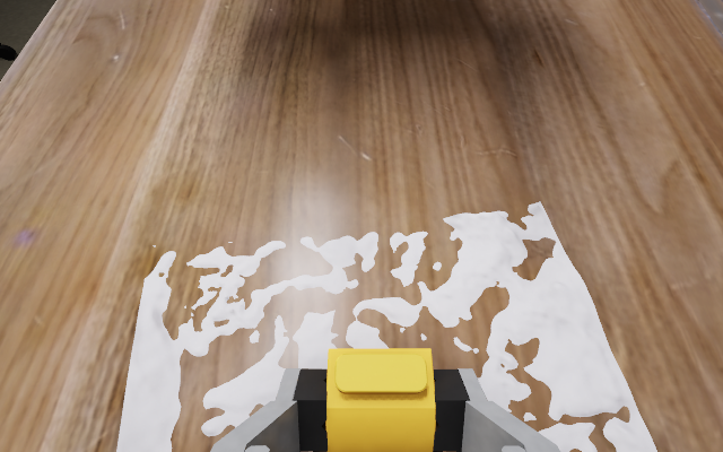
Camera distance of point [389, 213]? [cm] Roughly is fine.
19 centimeters.
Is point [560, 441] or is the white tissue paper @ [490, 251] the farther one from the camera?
The white tissue paper @ [490, 251].
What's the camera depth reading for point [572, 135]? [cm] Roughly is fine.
21 centimeters.
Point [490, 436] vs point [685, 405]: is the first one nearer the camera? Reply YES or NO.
YES.
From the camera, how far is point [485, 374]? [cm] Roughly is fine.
15 centimeters.
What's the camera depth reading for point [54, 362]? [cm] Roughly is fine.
16 centimeters.
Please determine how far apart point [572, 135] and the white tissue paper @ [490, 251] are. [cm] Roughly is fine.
9 centimeters.
